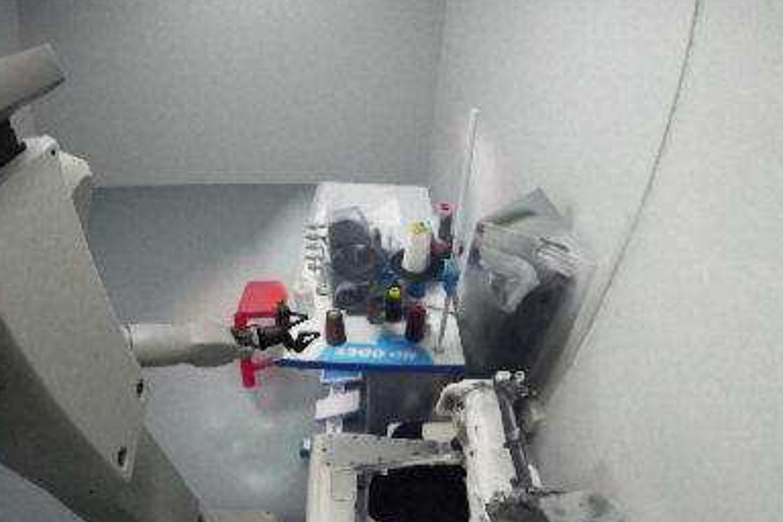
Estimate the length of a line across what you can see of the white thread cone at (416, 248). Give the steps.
Actual size ≈ 12.1 cm
Edges: (416, 222), (416, 270)
Apparent size = 270 - 222 = 48 px
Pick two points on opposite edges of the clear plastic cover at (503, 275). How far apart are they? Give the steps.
Actual size ≈ 17.6 cm
Edges: (479, 253), (524, 295)
Apparent size = √((524 - 479)² + (295 - 253)²) = 62 px
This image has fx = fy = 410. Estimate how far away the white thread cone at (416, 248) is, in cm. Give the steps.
Distance = focal length · actual size / apparent size = 410 · 12.1 / 48 = 103.4 cm
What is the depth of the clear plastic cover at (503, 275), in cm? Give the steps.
Distance = focal length · actual size / apparent size = 410 · 17.6 / 62 = 116.4 cm
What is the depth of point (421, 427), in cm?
132.3
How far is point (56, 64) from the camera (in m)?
0.269
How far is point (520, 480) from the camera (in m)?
0.568
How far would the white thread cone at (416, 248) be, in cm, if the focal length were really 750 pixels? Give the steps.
Distance = focal length · actual size / apparent size = 750 · 12.1 / 48 = 189.1 cm
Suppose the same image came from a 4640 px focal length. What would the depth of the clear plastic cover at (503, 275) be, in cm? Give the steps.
Distance = focal length · actual size / apparent size = 4640 · 17.6 / 62 = 1317.2 cm
